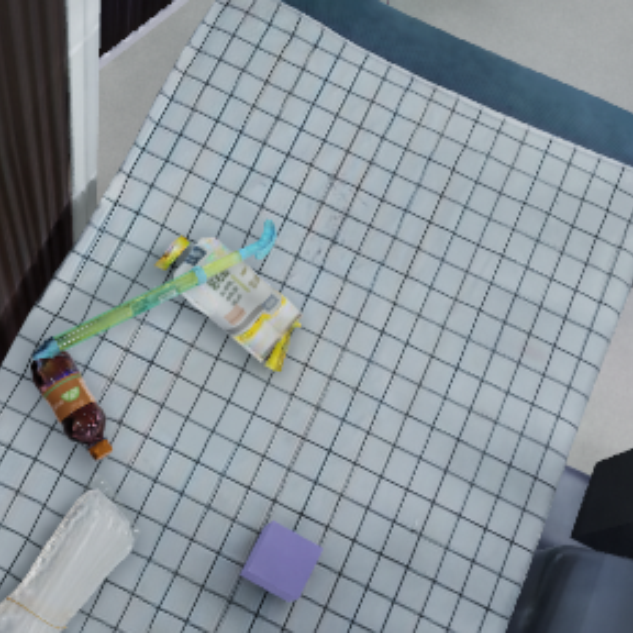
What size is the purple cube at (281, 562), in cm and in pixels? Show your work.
Physical size ≈ 7.7 cm
Edge pixels: (266, 590), (297, 534)
Size in the image = √((297 - 266)² + (590 - 534)²) = 64 px
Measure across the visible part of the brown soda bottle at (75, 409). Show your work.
Physical size ≈ 12.6 cm
Edge pixels: (45, 358), (96, 443)
Size in the image = √((96 - 45)² + (443 - 358)²) = 99 px
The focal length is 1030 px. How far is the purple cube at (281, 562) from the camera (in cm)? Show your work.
Distance = focal length × physical size / size in the image = 1030 × 7.7 / 64 = 123.9 cm
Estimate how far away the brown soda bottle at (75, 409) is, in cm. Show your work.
Distance = focal length × physical size / size in the image = 1030 × 12.6 / 99 = 131.1 cm
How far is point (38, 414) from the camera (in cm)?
134.3
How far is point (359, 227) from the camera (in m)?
1.458
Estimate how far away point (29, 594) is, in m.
1.219
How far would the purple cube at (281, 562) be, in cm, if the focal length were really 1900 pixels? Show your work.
Distance = focal length × physical size / size in the image = 1900 × 7.7 / 64 = 228.6 cm
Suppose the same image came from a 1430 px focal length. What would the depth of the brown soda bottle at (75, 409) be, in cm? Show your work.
Distance = focal length × physical size / size in the image = 1430 × 12.6 / 99 = 182.0 cm
